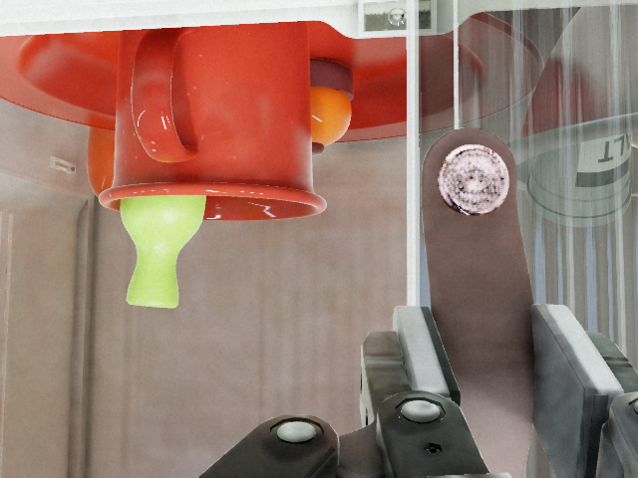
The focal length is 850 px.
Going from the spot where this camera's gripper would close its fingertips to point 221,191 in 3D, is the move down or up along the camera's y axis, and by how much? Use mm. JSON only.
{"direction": "up", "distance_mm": 40}

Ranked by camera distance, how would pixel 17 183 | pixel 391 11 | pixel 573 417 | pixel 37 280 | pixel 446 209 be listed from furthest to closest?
pixel 37 280 > pixel 17 183 > pixel 391 11 > pixel 446 209 > pixel 573 417

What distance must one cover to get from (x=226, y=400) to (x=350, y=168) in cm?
16.4

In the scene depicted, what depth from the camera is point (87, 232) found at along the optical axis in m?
0.549

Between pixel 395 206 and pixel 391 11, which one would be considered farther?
pixel 395 206

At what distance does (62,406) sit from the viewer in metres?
0.528

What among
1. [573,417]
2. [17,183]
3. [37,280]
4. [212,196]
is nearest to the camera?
[573,417]

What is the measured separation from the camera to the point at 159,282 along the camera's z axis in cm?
34.0

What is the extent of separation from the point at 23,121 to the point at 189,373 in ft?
0.599

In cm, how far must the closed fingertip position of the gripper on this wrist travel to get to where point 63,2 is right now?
16.8

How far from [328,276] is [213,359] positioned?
0.090 meters

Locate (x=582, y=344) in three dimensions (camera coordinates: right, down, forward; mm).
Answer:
(45, 18, 145)

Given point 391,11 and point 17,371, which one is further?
point 17,371

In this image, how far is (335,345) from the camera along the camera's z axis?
52.0 cm

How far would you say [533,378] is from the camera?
0.160 metres

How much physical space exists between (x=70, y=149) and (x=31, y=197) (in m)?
0.050

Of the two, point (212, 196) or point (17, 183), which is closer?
point (212, 196)

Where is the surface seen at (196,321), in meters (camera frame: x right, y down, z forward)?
(-0.077, 0.052, 0.538)

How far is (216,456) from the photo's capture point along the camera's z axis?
1.729ft

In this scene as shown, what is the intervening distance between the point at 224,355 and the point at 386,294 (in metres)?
0.108

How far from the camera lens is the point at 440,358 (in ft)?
0.461

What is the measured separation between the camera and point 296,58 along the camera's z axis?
13.23 inches

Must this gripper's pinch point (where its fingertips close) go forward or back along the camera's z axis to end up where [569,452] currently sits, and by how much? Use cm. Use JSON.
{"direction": "back", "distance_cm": 3.0}

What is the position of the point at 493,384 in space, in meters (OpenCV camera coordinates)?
(0.033, 0.027, 0.159)

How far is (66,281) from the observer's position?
53.4 cm

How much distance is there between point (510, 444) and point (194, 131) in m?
0.188

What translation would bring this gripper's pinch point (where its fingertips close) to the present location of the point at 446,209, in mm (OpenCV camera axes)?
(-4, -29, 7)
